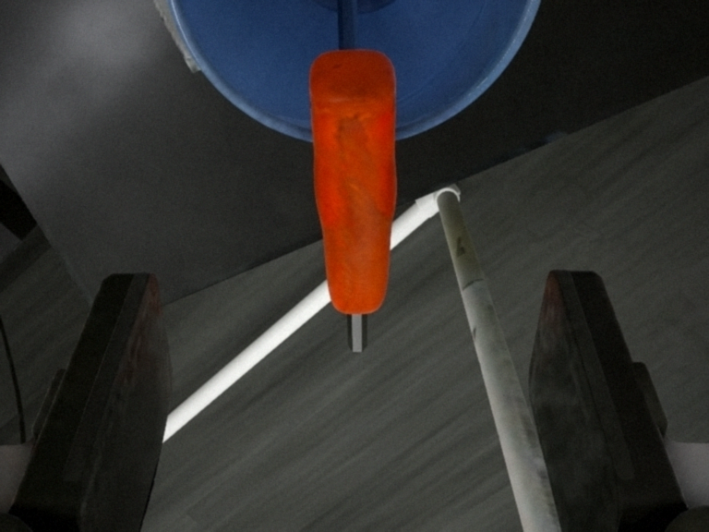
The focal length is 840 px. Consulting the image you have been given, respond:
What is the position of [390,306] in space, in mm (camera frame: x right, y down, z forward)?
(62, 70, 1455)

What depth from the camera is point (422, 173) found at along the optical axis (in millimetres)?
355

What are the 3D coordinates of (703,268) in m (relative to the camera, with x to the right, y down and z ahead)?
(0.595, 0.004, 1.423)

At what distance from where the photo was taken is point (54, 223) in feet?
1.196

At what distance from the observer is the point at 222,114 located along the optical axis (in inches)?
13.59

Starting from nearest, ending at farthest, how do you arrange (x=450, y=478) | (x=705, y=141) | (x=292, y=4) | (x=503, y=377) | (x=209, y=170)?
1. (x=292, y=4)
2. (x=209, y=170)
3. (x=503, y=377)
4. (x=705, y=141)
5. (x=450, y=478)

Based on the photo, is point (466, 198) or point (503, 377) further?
point (466, 198)

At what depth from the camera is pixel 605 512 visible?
82mm

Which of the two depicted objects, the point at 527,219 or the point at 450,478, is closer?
the point at 527,219

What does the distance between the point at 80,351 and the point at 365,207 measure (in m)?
0.104

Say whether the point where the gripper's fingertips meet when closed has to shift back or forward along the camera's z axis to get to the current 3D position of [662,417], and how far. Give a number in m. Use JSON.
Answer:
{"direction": "back", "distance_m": 0.030}

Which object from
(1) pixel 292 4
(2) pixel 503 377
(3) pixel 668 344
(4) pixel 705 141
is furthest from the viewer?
(3) pixel 668 344

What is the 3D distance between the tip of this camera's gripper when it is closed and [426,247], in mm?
1304

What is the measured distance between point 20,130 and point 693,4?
27.7 centimetres

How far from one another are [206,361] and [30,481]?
1451 mm

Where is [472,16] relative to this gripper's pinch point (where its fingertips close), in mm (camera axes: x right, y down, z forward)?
(34, -77, 122)

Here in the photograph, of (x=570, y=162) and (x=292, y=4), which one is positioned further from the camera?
(x=570, y=162)

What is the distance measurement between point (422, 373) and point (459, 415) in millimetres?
113

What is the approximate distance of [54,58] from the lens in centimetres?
33.7

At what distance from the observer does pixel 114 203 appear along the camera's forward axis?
1.183 ft

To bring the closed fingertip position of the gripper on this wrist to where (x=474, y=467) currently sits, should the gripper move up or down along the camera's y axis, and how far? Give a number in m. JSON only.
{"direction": "down", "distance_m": 0.377}

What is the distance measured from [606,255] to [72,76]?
1.206m

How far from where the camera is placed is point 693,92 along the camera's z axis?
130.6 cm

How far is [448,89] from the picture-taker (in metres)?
0.217

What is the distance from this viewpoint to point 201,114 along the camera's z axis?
1.133 ft

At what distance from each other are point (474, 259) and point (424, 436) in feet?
1.928

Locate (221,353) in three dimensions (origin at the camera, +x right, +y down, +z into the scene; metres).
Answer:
(-0.239, 0.156, 1.495)
